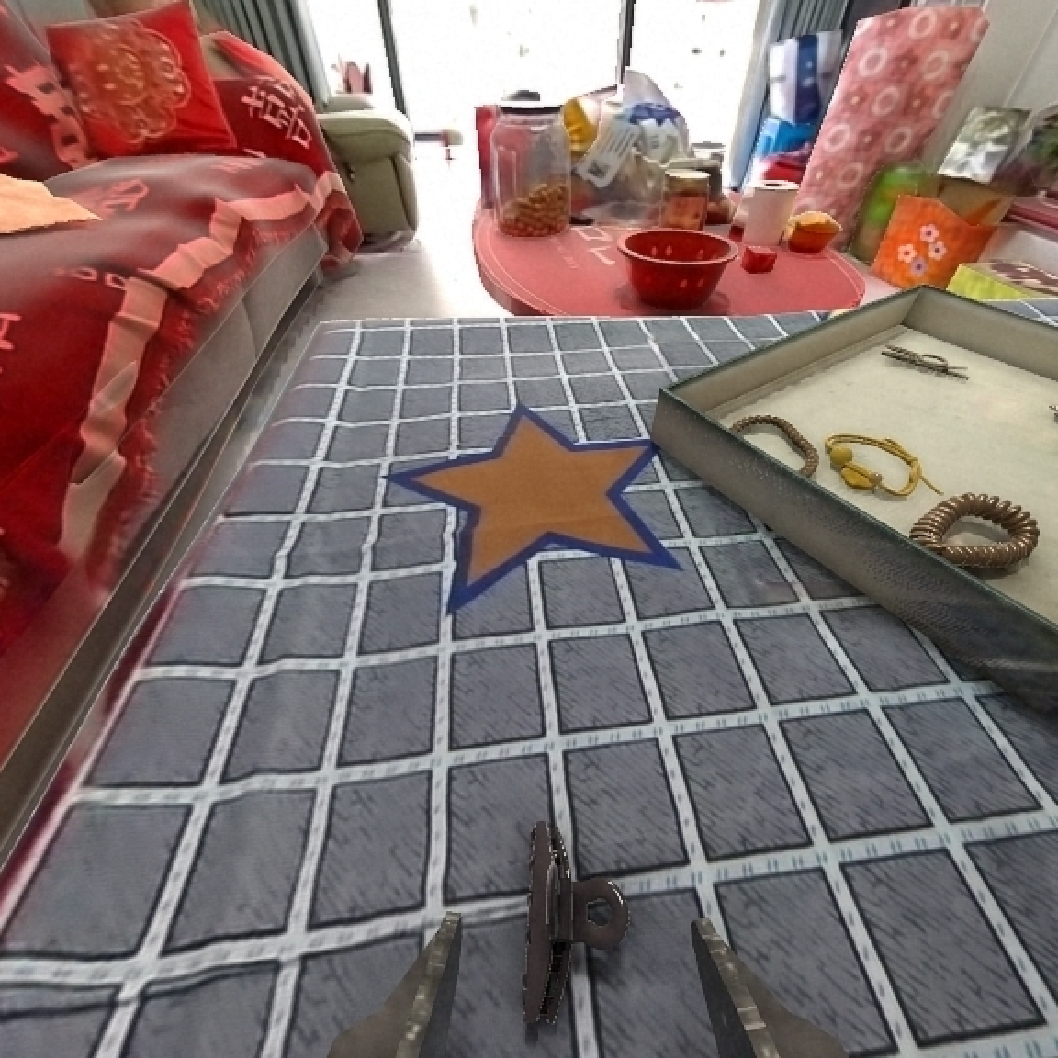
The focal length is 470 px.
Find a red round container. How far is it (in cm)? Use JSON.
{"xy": [691, 267], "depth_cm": 63.8}
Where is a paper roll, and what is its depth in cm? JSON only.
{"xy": [765, 199], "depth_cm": 87.8}
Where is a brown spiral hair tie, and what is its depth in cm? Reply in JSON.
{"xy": [1016, 526], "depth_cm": 21.9}
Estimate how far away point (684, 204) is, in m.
0.94
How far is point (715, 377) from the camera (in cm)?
28.5
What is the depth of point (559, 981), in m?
0.12
